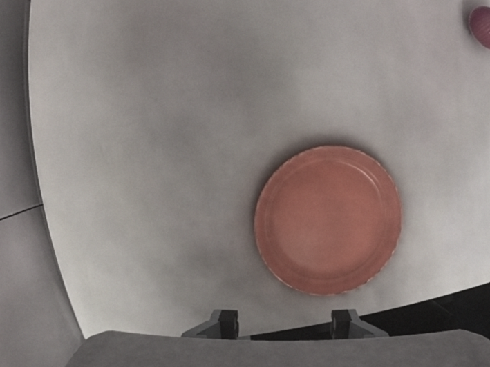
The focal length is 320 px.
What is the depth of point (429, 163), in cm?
43.0
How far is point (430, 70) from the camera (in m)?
0.40
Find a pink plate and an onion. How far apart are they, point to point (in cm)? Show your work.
Pink plate: pixel (305, 212), depth: about 42.0 cm
Onion: pixel (486, 29), depth: about 33.6 cm
Offset in the image plane: about 37.6 cm
Depth offset = 42.0 - 33.6 = 8.4 cm
Total distance = sqrt(offset in the image plane^2 + depth offset^2) = sqrt(37.6^2 + 8.4^2) = 38.5 cm
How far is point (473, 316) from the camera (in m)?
0.63
